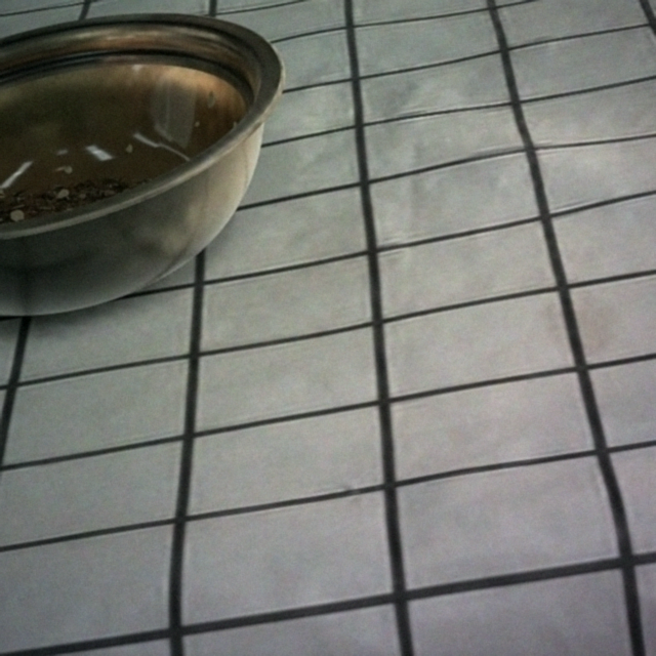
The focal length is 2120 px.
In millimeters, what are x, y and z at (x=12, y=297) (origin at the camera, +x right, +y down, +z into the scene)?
(-82, -8, 550)

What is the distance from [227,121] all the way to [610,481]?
0.20 meters

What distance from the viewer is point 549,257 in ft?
1.80

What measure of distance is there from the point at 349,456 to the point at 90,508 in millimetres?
60

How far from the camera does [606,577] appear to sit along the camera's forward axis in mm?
437

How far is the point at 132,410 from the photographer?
52.3 centimetres

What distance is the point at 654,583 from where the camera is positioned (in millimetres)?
436

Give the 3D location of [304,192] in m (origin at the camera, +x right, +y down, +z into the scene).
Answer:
(-0.007, -0.039, 0.605)

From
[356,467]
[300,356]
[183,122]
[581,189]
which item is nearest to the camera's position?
[356,467]

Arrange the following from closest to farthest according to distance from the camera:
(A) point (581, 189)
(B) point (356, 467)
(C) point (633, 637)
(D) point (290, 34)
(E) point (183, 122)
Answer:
(C) point (633, 637) < (B) point (356, 467) < (A) point (581, 189) < (E) point (183, 122) < (D) point (290, 34)

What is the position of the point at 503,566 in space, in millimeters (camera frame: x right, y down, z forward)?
(37, 50, 441)

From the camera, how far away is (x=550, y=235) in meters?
0.56

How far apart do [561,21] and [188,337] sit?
197 mm

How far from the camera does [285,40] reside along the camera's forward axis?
0.70 meters

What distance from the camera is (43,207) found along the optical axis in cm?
61.5

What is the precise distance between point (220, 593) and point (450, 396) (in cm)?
8.4

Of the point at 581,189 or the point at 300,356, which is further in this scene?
the point at 581,189

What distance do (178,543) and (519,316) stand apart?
11.2 centimetres

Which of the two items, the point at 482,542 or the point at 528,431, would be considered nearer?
the point at 482,542

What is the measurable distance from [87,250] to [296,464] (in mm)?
91

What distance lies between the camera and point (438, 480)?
1.536 ft

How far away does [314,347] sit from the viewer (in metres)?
0.53
